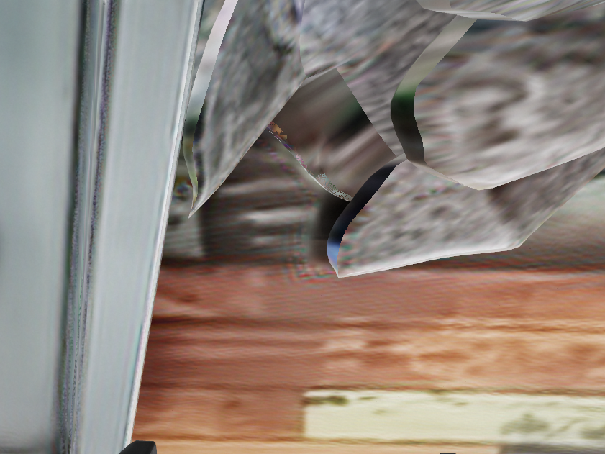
In gripper coordinates, how is the surface at x=29, y=89 offset from the fingertips, in centimeters? No need to be exact. Answer in JSON. Positive means right and up and forward.
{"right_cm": -5, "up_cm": 4, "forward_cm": 6}
The gripper tips — how far from the surface at x=478, y=34, in centimeters? No need to be exact. Answer in JSON.
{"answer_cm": 7}
